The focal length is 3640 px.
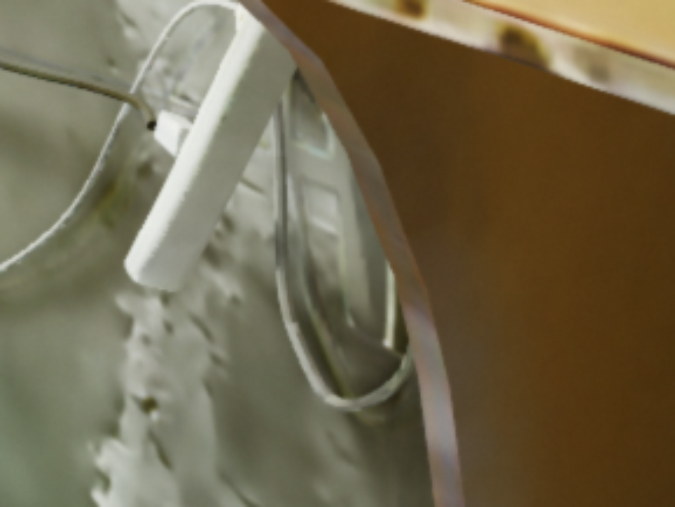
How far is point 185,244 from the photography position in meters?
1.477

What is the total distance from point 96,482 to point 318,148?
9.41 inches

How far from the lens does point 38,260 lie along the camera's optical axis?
5.426 ft

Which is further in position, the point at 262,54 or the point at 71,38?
the point at 71,38

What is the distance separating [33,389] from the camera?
168.2 centimetres

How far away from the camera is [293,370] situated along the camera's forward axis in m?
1.567

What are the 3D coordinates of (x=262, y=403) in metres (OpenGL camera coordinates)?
(-0.033, -0.065, -1.586)

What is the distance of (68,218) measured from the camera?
1.613 m

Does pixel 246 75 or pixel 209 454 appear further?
pixel 209 454

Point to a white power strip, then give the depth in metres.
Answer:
(220, 148), 1.462 metres

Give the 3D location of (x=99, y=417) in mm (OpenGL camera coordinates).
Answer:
(-109, -75, -1659)

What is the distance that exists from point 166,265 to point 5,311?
221 mm

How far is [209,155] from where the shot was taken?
57.45 inches

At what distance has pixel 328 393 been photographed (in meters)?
1.540

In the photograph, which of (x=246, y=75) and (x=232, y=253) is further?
(x=232, y=253)

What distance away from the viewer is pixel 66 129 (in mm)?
1615

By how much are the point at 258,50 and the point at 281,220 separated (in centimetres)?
10.5
